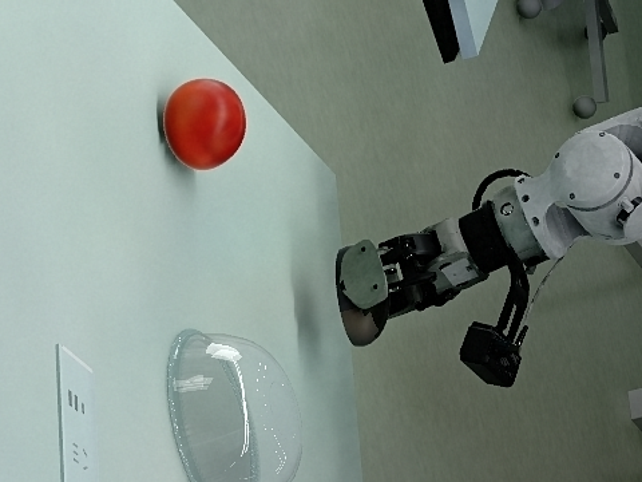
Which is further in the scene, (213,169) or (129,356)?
(213,169)

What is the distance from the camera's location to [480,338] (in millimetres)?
2814

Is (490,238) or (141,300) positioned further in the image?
(490,238)

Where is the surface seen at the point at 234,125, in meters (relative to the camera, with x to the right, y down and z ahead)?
(-0.073, -0.098, 2.706)

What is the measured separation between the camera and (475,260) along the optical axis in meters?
2.850

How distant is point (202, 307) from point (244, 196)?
19.4cm

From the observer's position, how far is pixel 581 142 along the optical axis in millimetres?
2809

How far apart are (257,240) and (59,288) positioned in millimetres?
461

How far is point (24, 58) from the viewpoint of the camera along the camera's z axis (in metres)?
2.487

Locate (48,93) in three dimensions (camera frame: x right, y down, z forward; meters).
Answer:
(-0.215, -0.117, 2.514)

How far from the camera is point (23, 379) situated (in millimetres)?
2334

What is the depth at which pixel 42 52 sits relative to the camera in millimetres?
2522

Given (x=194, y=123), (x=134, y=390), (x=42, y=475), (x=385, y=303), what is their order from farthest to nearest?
(x=385, y=303), (x=194, y=123), (x=134, y=390), (x=42, y=475)

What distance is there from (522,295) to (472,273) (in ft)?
0.175

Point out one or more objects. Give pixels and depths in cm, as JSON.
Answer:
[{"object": "clear round glass bowl", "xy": [217, 376], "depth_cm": 258.5}, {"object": "red tomato", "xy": [202, 117], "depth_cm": 269.4}]

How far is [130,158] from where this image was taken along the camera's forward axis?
263.9cm

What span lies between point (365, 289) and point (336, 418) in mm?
156

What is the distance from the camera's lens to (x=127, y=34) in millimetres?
2705
